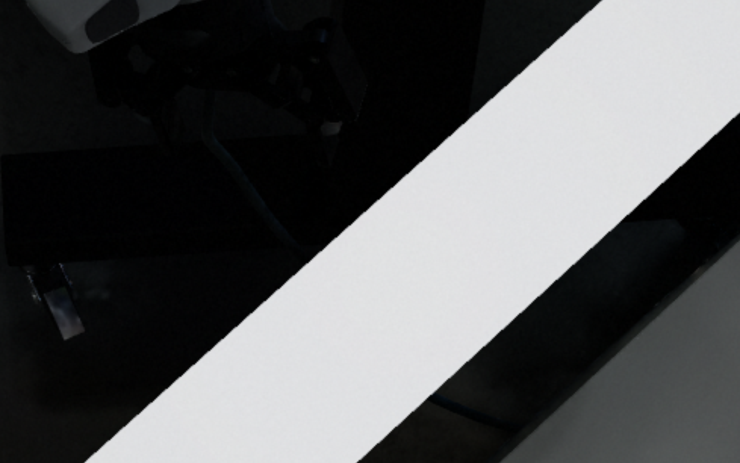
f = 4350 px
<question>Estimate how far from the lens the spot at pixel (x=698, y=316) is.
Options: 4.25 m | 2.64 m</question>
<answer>2.64 m</answer>
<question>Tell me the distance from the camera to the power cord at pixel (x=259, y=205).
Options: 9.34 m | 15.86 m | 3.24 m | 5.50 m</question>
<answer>3.24 m</answer>
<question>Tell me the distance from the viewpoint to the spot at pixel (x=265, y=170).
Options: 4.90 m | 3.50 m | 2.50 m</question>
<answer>3.50 m</answer>
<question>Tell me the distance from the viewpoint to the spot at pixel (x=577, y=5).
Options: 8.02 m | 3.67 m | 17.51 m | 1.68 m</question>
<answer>3.67 m</answer>
